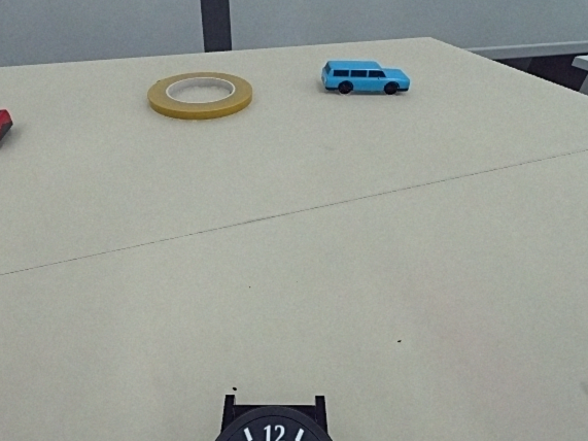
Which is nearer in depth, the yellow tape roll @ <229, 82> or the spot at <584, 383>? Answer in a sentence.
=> The spot at <584, 383> is the nearer one.
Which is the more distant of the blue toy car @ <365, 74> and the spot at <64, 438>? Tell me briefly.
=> The blue toy car @ <365, 74>.
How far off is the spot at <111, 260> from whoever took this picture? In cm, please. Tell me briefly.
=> Somewhere near 21.2 centimeters.
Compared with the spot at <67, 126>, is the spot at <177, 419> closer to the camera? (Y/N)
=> Y
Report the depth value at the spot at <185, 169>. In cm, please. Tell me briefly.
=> Somewhere near 28.3 centimeters.
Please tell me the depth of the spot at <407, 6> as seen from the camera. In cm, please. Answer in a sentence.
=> It's roughly 73.8 centimeters from the lens.
